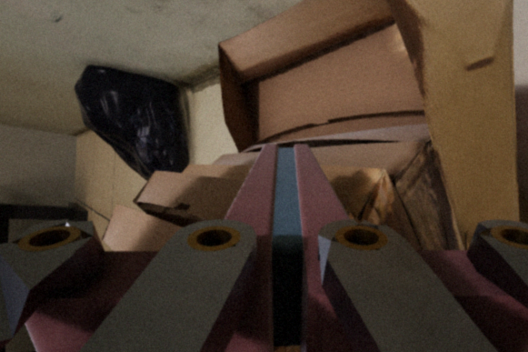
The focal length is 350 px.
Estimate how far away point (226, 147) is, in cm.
51.9
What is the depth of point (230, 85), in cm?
24.8
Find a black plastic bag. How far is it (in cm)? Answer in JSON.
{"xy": [115, 108], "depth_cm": 56.0}
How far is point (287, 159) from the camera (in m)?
0.091
